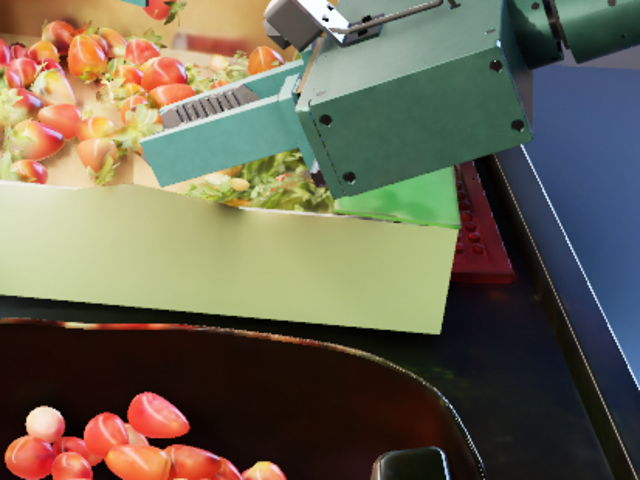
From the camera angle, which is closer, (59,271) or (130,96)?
(59,271)

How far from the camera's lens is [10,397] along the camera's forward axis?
70.1cm

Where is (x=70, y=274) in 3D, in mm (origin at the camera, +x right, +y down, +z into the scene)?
(-134, 19, 779)

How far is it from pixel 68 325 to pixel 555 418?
25.5cm

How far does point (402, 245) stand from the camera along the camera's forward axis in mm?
761

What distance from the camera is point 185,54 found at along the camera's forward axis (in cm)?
105.6

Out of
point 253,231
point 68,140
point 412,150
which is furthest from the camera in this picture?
point 68,140

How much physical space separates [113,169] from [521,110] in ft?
1.308

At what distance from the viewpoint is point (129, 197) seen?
74.7 centimetres

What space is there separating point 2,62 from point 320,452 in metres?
0.414

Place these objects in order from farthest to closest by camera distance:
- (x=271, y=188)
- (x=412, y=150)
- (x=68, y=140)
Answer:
(x=68, y=140), (x=271, y=188), (x=412, y=150)

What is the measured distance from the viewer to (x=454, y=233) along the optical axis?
75.6 cm

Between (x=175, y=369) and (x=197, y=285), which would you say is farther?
(x=197, y=285)

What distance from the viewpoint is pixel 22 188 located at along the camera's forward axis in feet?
2.457

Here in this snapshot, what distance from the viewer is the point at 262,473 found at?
0.673 m

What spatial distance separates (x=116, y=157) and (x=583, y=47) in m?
0.391

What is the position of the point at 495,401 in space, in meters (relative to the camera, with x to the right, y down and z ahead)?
(0.093, 0.086, 0.757)

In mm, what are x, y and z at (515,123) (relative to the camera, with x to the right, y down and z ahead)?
(78, -47, 567)

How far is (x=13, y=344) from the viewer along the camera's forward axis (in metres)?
0.686

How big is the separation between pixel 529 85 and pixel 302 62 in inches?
4.54

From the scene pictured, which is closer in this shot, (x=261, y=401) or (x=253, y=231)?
(x=261, y=401)

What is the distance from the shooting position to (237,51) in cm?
101.4

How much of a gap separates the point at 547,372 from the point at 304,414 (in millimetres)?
158
